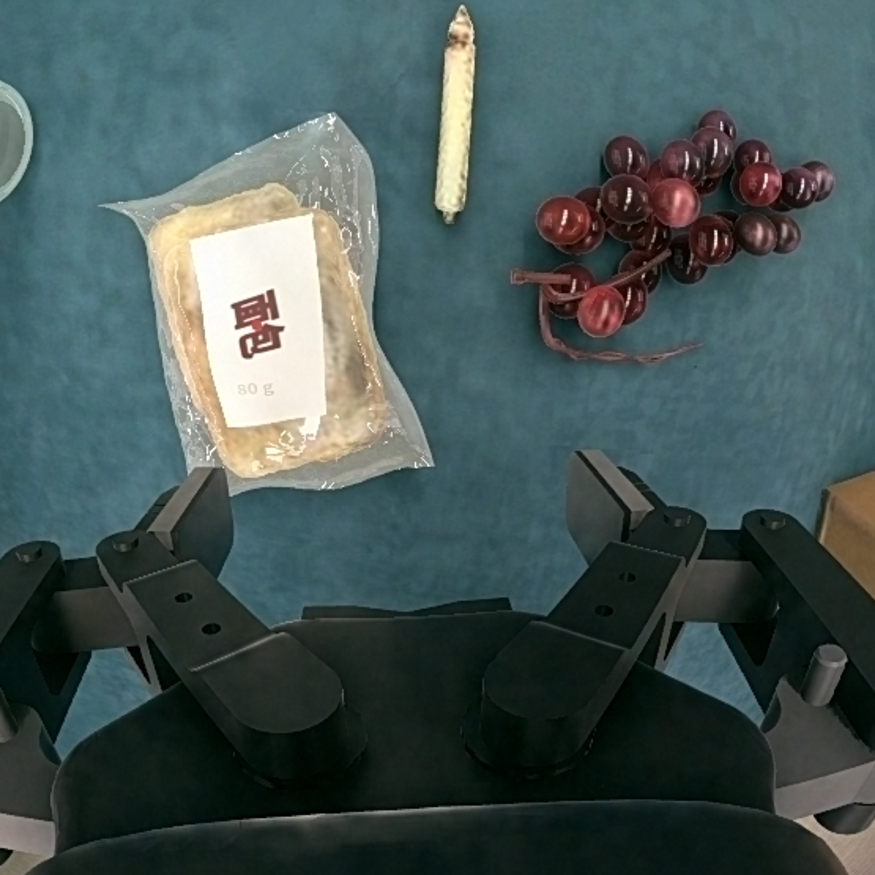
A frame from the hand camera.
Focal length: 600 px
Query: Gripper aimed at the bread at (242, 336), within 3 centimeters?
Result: no
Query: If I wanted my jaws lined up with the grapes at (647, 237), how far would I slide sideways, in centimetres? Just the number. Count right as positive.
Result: 10.8
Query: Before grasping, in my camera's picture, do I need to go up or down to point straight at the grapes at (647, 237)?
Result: up
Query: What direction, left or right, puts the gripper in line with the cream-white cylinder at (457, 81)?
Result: right
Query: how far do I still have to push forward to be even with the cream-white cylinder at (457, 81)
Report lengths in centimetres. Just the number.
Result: 10.5
